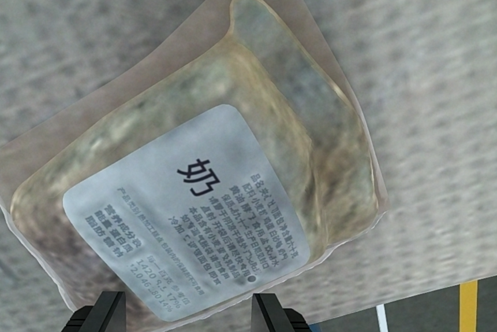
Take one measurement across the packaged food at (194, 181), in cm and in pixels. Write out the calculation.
Actual size ≈ 12.7 cm
Edges: (55, 283), (343, 73)
Size in pixels = √((343 − 55)² + (283 − 73)²) = 356 px
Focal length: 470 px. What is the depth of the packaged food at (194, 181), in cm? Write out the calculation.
Distance = focal length × actual size ÷ size in pixels = 470 × 12.7 ÷ 356 = 16.8 cm
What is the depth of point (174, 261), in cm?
17.0
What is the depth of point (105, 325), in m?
0.124
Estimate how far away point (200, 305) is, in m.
0.185
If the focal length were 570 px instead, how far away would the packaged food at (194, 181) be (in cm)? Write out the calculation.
Distance = focal length × actual size ÷ size in pixels = 570 × 12.7 ÷ 356 = 20.3 cm
